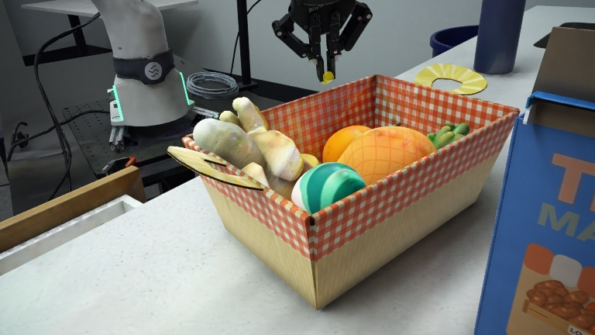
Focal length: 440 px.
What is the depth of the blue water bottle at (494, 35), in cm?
78.1
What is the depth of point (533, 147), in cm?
23.1
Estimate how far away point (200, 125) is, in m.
0.35
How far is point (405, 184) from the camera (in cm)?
32.2
